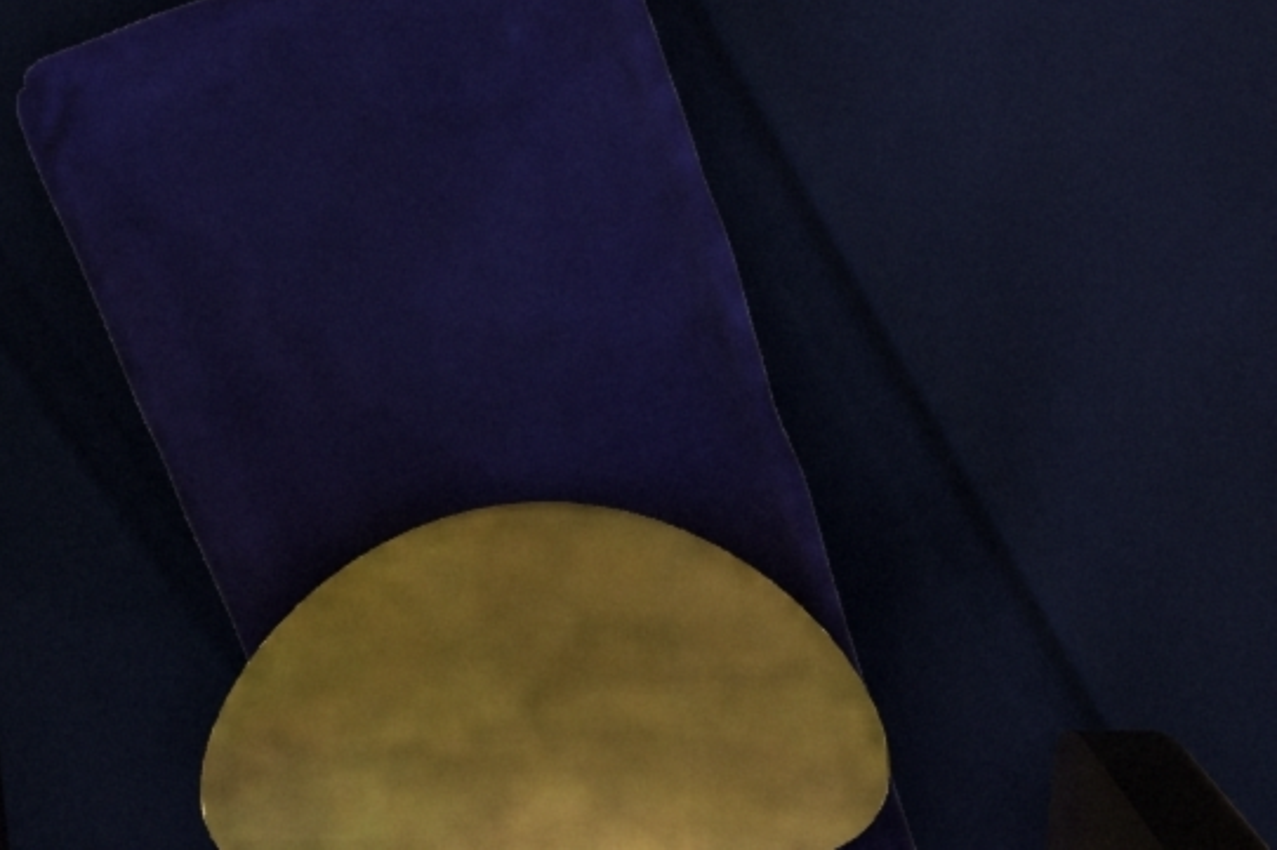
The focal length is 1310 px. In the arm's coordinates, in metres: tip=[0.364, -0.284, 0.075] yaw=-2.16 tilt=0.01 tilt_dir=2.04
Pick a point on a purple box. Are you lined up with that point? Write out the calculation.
Purple box: pixel (319, 361)
Where the gripper would land: (526, 737)
Offset right in the image ~ -0.017 m
Offset up in the image ~ 0.031 m
Image right, in the arm's axes = (cos(yaw), sin(yaw)) = (cos(-2.16), sin(-2.16)) = (-0.556, -0.831)
Image up, in the arm's axes = (-sin(yaw), cos(yaw)) = (0.831, -0.556)
Move = offset right * image right + offset up * image up = -0.017 * (-0.556, -0.831) + 0.031 * (0.831, -0.556) = (0.035, -0.003) m
Target = tip + move = (0.364, -0.284) + (0.035, -0.003) = (0.399, -0.287) m
Distance to move = sqrt(0.035**2 + (-0.003)**2) = 0.035 m
Lined up (within 0.02 m)? 0.035 >= 0.02, so no
